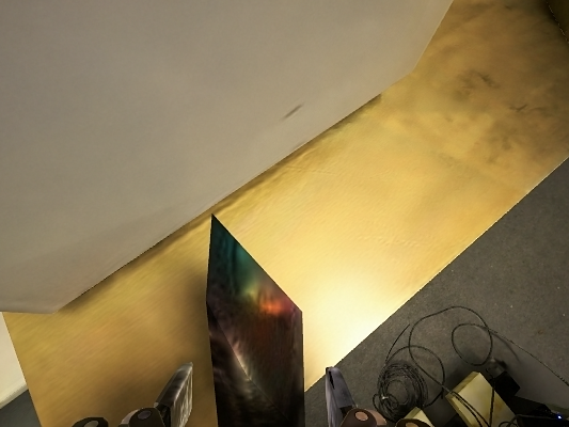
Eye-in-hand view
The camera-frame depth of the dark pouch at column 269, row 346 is 5 inches.
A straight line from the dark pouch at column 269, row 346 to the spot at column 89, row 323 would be 7 inches long.
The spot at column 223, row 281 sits 4 inches from the camera.
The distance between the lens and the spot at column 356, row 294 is 10 inches.
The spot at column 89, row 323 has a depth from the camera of 9 inches.
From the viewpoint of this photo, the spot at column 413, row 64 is 11 inches away.
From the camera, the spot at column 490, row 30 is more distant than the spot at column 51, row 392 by 7 inches.
